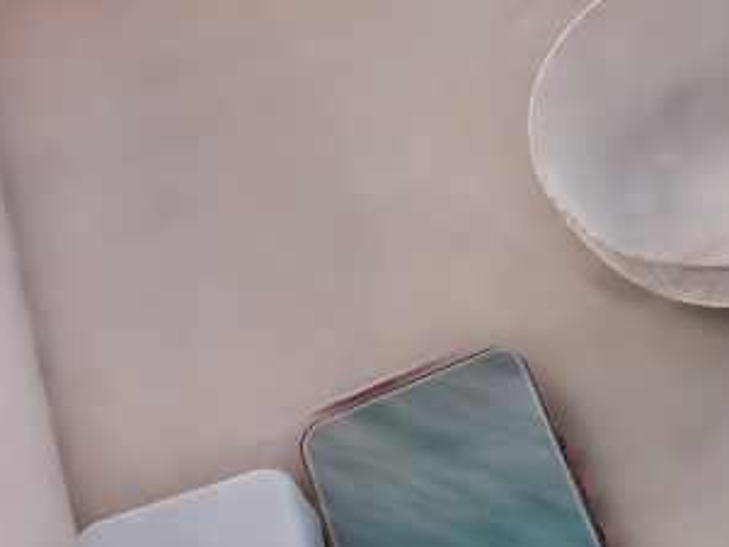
### Estimate the camera's range to the surface at (x=703, y=37).
(A) 59.4 centimeters (B) 41.3 centimeters (C) 122.6 centimeters (D) 85.3 centimeters
A

### Estimate the camera's range to the surface at (x=427, y=402).
(A) 23.7 centimeters (B) 56.8 centimeters (C) 36.7 centimeters
B

### Estimate the camera's range to the surface at (x=553, y=504).
(A) 32.5 centimeters (B) 53.8 centimeters (C) 11.9 centimeters (D) 19.7 centimeters
B

### Estimate the camera's range to the surface at (x=379, y=487).
(A) 7.4 centimeters (B) 55.7 centimeters (C) 14.5 centimeters (D) 28.5 centimeters
B

### Estimate the camera's range to the surface at (x=311, y=468).
(A) 6.4 centimeters (B) 56.7 centimeters (C) 27.5 centimeters (D) 13.3 centimeters
B

### Estimate the camera's range to the surface at (x=722, y=180).
(A) 59.0 centimeters (B) 128.9 centimeters (C) 281.6 centimeters
A

### Could you estimate how far the surface at (x=558, y=436) is from the camera?
(A) 55.0 centimeters (B) 79.0 centimeters (C) 38.2 centimeters (D) 113.5 centimeters
A

### I'd like to know the distance between the surface at (x=558, y=436) and the surface at (x=553, y=504).
(A) 1.0 centimeters (B) 2.2 centimeters
B

